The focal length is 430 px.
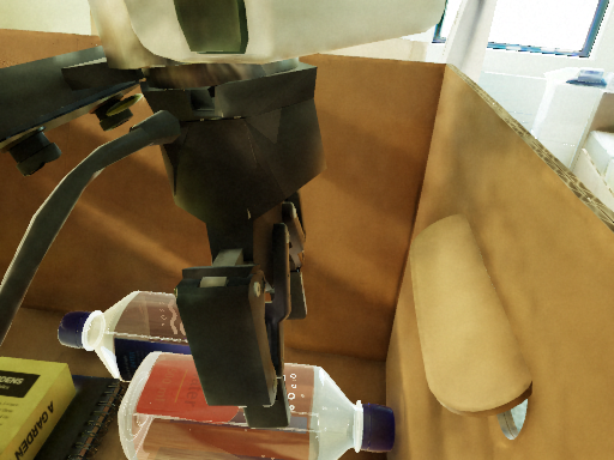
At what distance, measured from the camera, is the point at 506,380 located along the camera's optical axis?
0.12 meters

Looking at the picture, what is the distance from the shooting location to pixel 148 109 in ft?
0.99

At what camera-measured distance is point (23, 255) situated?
0.276ft

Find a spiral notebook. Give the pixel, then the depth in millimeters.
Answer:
(78, 423), 308 millimeters

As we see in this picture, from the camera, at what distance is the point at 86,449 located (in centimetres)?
30.2

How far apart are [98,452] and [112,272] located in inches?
5.79

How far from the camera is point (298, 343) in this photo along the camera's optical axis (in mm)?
396

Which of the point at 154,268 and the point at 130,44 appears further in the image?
the point at 154,268

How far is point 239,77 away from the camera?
151mm

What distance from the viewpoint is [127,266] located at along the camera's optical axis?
378 millimetres

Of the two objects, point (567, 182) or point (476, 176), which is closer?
point (567, 182)

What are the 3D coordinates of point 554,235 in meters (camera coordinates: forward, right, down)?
(0.108, 0.062, 0.001)

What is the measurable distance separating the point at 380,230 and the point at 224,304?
0.20 m

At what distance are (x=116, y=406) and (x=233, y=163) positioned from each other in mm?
264

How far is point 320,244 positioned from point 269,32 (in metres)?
0.25

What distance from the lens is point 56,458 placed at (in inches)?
11.23

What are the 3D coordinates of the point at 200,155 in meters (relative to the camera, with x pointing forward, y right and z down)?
(0.161, -0.040, -0.028)

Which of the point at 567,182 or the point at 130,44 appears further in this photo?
the point at 130,44
